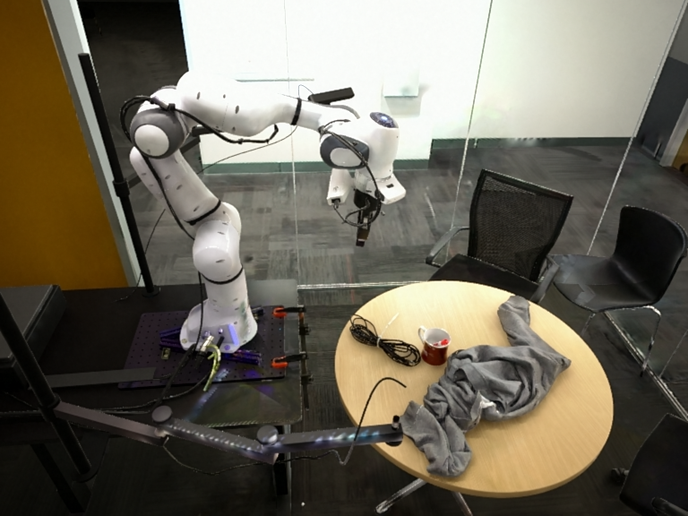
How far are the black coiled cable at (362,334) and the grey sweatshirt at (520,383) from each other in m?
approximately 0.55m

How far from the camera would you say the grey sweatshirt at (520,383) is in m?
approximately 1.54m

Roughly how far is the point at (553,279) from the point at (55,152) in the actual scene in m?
approximately 2.51m

